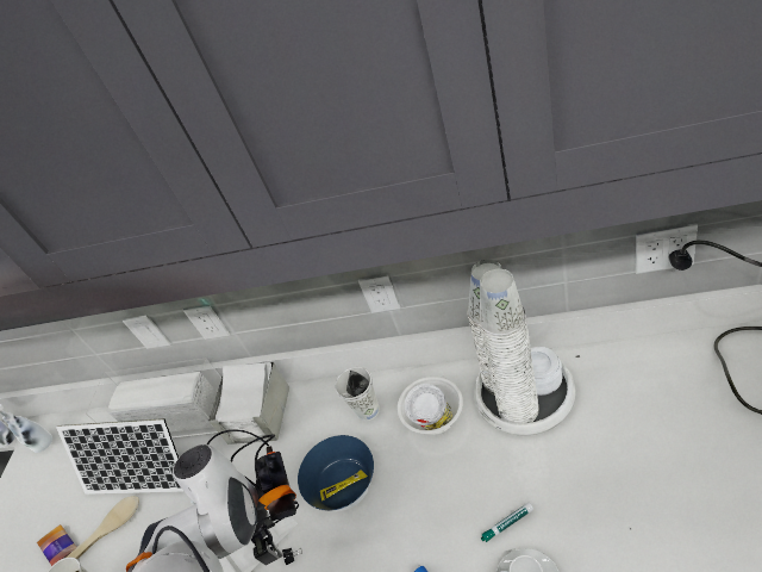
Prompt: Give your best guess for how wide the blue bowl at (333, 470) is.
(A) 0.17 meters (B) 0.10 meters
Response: (A)

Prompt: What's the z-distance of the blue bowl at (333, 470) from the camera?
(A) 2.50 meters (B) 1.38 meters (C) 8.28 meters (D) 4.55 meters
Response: (B)

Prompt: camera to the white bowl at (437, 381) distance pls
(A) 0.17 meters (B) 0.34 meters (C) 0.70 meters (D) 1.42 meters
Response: (D)

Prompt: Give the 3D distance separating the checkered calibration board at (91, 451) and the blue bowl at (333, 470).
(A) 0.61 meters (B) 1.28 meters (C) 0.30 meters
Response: (A)

